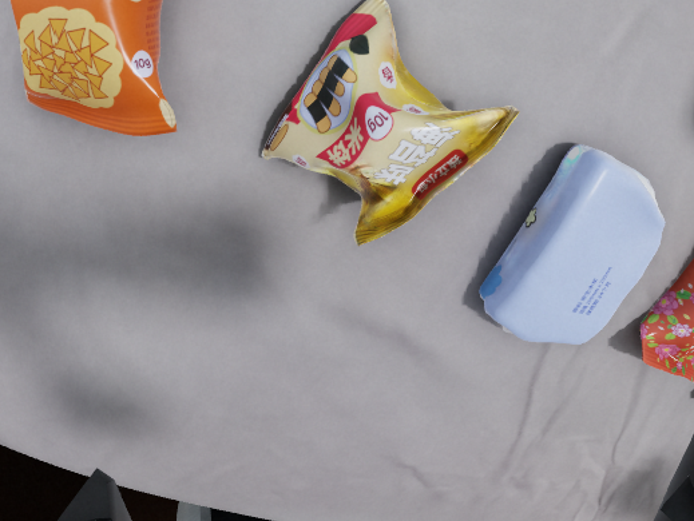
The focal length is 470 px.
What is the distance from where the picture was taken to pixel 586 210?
19.2 cm

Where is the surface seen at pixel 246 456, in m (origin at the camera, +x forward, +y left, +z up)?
(0.310, 0.073, -0.137)

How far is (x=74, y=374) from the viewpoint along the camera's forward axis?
0.267 m

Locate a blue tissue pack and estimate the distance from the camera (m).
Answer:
[562, 297], 0.218 m

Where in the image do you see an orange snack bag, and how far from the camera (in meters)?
(100,48), 0.147 meters

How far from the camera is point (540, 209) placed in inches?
8.35

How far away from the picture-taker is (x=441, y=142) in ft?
0.556

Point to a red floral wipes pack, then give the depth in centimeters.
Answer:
(686, 339), 24.7 centimeters

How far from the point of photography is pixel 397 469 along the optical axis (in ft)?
1.066

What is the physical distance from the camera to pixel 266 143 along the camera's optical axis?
0.663 feet

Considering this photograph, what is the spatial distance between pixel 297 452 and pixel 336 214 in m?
0.179

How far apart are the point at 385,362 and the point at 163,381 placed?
138 millimetres

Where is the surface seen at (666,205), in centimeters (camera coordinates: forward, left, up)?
(22.8, -18.4, 3.4)

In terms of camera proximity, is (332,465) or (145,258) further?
(332,465)

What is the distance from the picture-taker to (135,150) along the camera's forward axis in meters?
0.208

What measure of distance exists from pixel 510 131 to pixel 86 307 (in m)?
0.247

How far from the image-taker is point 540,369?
0.915 feet

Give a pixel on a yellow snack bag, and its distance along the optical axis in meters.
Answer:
[341,120], 0.177 meters

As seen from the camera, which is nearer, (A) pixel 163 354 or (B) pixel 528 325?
(B) pixel 528 325

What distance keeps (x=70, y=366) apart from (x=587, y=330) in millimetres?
315

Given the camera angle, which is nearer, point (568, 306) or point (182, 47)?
point (182, 47)
